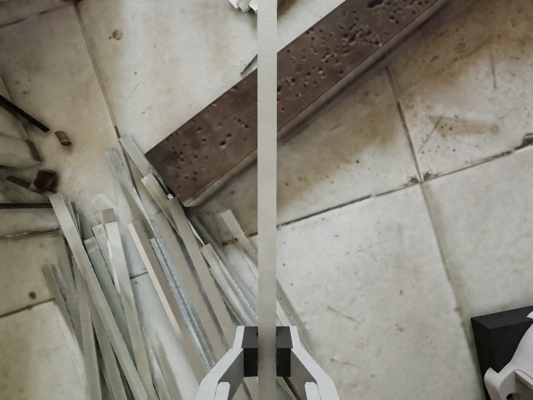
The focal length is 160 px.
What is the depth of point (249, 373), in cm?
9.1
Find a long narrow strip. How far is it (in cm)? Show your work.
Location: (100, 276)
Endpoints: (89, 239), (134, 354)
Size in pixels = sqrt((134 - 89)**2 + (354 - 239)**2) = 123 px
Physical size ~ 13.2 cm
Depth = focal length * physical size / size in pixels = 160 * 13.2 / 123 = 17.2 cm
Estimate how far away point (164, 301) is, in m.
0.163
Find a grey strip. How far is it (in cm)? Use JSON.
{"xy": [239, 237], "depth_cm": 17.2}
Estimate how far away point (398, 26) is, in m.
0.144
